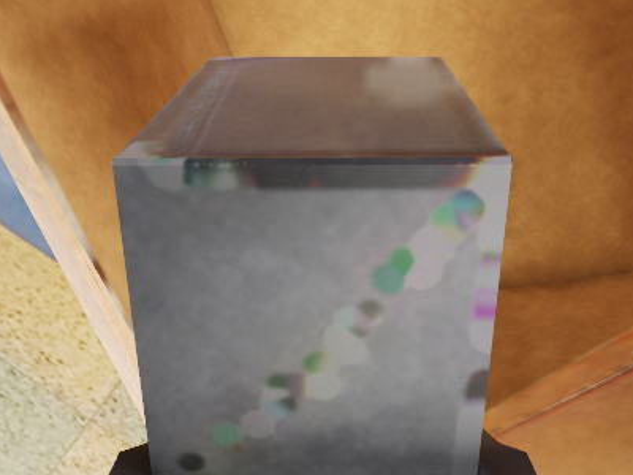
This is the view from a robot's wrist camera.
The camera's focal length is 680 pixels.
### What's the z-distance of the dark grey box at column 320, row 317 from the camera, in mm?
132 mm

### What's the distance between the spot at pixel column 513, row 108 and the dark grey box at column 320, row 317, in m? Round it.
0.43 m

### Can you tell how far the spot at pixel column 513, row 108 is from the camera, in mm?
521 mm

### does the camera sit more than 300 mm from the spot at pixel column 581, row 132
Yes

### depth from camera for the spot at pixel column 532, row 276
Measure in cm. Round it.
58 cm

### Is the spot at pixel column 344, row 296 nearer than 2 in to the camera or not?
No

